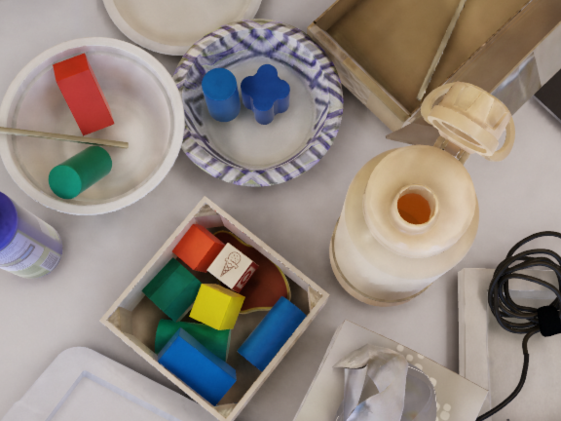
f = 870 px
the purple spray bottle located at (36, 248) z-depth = 69.4 centimetres
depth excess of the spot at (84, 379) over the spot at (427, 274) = 15.8 centimetres
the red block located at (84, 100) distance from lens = 74.4 centimetres
